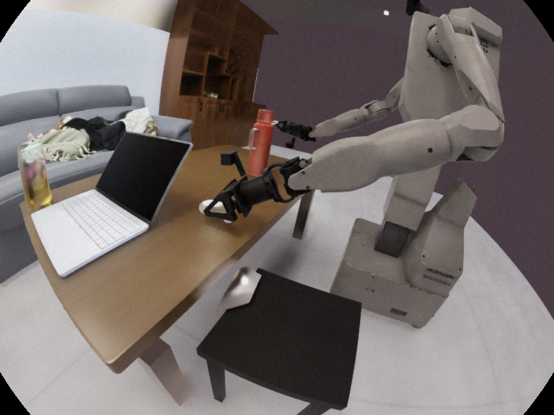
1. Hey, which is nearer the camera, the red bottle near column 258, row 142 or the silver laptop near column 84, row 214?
silver laptop
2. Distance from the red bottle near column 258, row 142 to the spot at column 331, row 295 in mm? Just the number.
614
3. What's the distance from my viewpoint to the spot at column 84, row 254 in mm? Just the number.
299
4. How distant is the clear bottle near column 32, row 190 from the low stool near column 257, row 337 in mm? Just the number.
693
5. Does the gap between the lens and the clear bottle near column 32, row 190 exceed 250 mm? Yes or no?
yes
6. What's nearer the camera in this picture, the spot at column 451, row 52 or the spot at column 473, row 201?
spot at column 451, row 52
